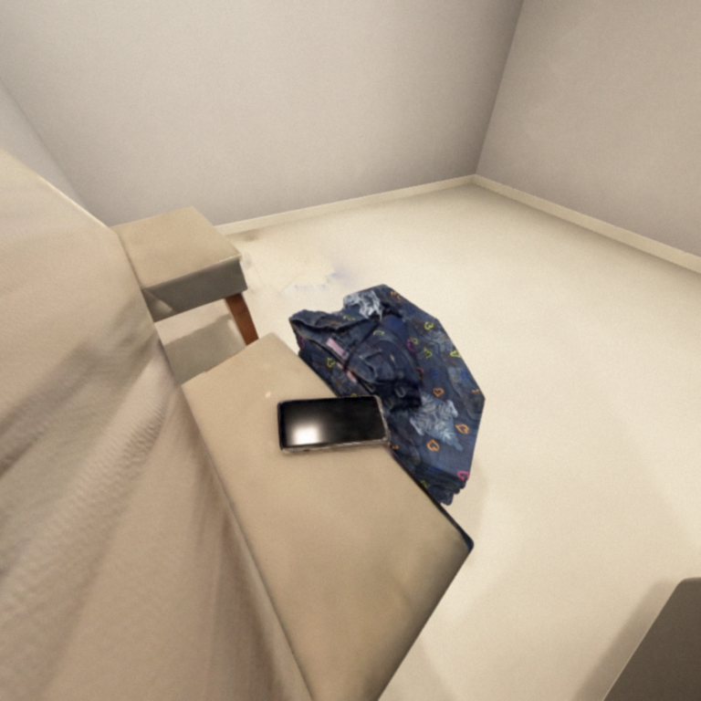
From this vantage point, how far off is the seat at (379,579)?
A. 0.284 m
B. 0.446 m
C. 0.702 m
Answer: A
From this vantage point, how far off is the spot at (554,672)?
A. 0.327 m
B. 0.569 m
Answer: B
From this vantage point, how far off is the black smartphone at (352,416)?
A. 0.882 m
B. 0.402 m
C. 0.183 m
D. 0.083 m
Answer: B
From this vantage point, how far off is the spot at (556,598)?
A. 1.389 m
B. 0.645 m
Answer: B
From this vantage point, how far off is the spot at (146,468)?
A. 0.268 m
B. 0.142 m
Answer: A
